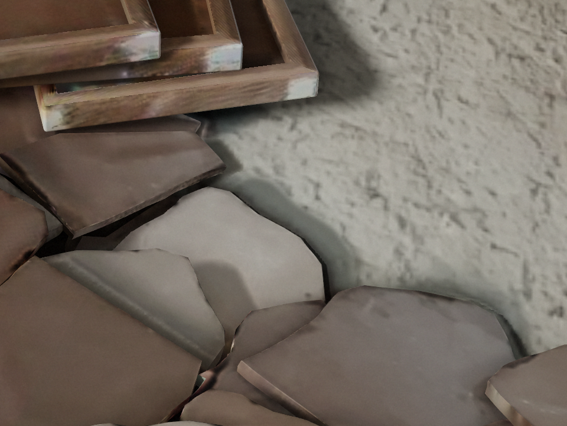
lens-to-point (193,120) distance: 862 millimetres
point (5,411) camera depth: 678 millimetres
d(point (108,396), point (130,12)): 207 millimetres
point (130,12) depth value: 819 millimetres
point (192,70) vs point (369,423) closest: Point (369,423)
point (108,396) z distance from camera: 698 millimetres
